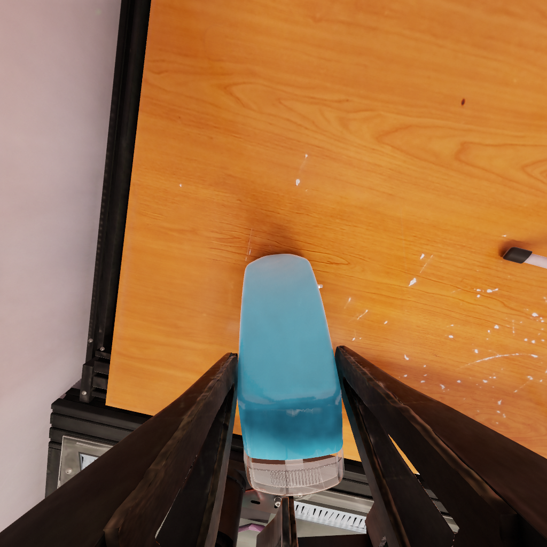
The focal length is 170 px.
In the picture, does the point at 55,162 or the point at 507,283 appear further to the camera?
the point at 507,283

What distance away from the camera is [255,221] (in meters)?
0.244

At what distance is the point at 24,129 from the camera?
0.190 meters

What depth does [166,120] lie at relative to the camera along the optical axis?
226 mm

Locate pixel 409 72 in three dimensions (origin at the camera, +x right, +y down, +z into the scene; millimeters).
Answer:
(170, -250, 215)

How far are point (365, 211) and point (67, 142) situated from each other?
40.9cm

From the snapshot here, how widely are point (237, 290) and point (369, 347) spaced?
0.224 meters

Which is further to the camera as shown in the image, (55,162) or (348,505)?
(348,505)

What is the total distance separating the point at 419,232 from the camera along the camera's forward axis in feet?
0.798

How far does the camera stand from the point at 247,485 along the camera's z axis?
0.279 meters

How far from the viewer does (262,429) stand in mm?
61

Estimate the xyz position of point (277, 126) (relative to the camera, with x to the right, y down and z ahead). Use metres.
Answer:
(0.005, -0.192, 0.226)

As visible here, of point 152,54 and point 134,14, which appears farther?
point 134,14

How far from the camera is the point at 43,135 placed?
0.673ft

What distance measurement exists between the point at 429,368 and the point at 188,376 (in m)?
0.387

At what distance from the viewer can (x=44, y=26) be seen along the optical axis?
0.186 m

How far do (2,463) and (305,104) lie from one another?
0.649m
